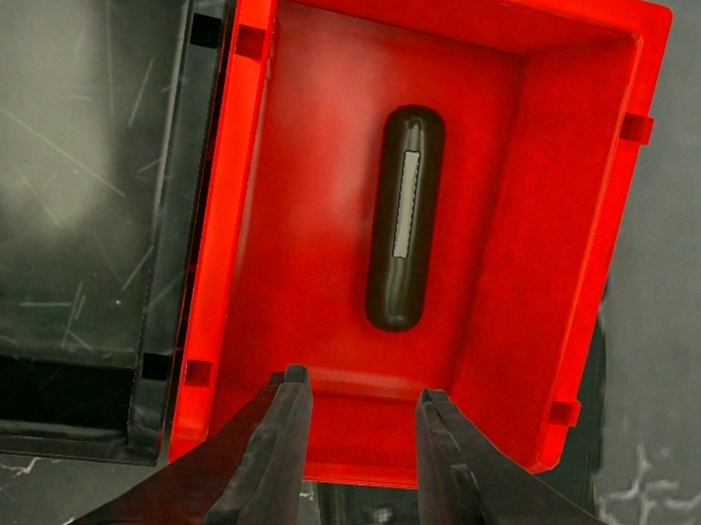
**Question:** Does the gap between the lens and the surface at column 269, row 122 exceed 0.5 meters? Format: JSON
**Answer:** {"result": false}

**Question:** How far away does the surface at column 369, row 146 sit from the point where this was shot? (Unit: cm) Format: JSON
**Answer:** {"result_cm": 27.1}

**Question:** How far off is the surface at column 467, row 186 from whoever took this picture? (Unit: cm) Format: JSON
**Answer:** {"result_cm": 28.2}

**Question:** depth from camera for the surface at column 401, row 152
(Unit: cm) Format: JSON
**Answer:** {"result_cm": 24.9}

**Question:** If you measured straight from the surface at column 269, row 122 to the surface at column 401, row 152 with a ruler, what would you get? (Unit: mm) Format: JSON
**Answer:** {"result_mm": 51}

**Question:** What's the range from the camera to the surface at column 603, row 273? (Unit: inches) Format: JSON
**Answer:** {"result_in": 8.4}

